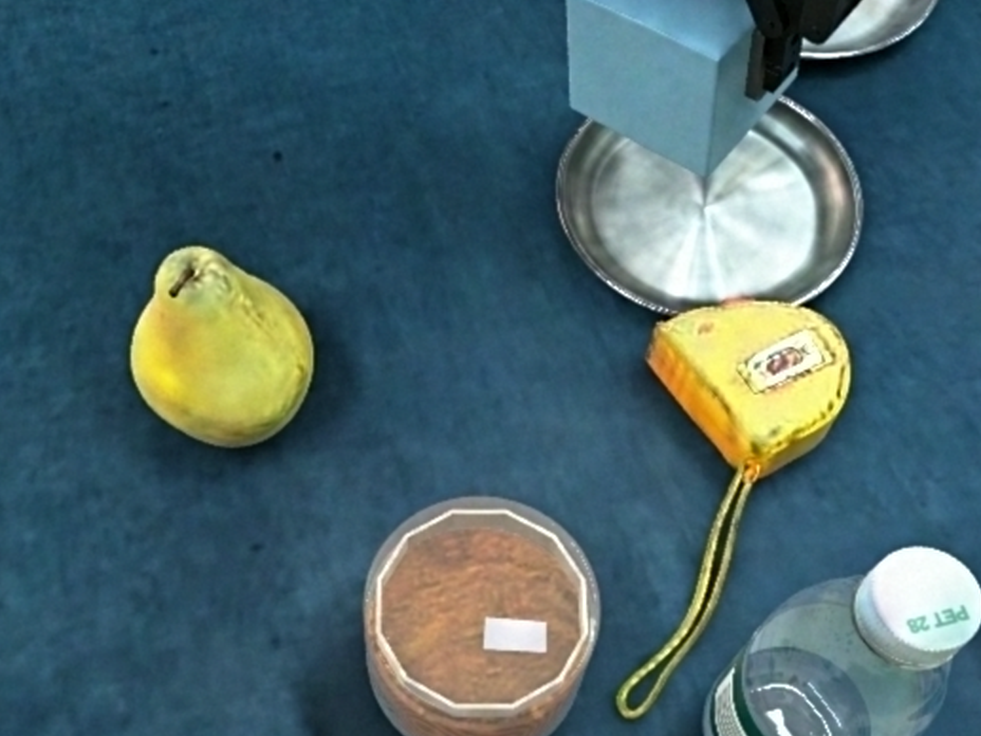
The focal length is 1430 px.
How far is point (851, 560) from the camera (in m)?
0.588
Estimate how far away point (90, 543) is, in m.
0.593
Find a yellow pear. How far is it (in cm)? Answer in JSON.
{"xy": [224, 340], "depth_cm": 55.9}
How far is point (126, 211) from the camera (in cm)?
66.5
